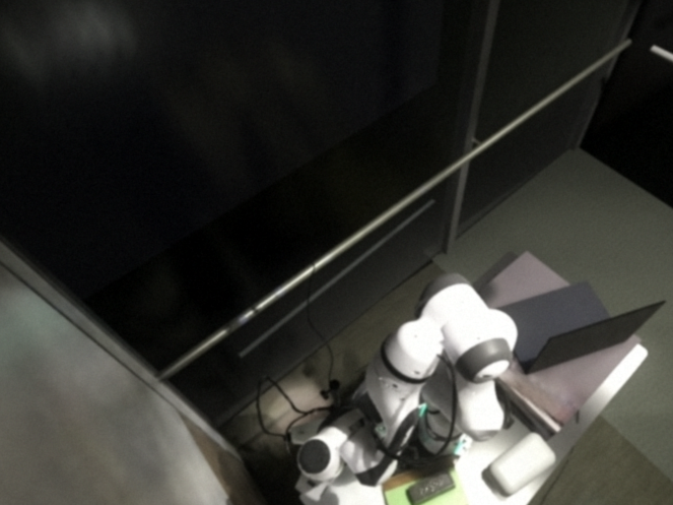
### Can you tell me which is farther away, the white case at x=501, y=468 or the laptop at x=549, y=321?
The laptop

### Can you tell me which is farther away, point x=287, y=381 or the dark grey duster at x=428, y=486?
Point x=287, y=381

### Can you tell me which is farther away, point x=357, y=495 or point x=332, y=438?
Point x=357, y=495

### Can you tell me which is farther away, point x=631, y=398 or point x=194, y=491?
Point x=631, y=398

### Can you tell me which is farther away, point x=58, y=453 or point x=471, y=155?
Point x=471, y=155

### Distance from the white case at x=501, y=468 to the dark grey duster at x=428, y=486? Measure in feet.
~0.7 feet

